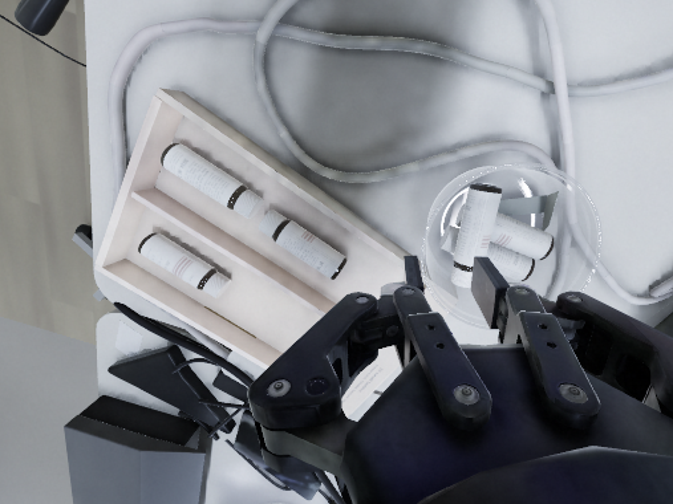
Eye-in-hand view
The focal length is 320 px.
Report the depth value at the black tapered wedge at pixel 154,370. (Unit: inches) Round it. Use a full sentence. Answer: Measured from the camera, the black tapered wedge at pixel 154,370 is 15 in away.
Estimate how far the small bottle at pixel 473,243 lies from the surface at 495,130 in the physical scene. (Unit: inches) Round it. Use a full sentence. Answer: The 3D distance between the surface at 495,130 and the small bottle at pixel 473,243 comes to 4 in.
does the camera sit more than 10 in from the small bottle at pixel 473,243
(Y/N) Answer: N.
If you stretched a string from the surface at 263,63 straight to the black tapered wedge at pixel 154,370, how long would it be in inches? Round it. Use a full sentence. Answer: The 3D distance between the surface at 263,63 and the black tapered wedge at pixel 154,370 comes to 13 in.
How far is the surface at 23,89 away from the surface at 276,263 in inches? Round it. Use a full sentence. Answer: Taking depth into account, the surface at 23,89 and the surface at 276,263 are 51 in apart.
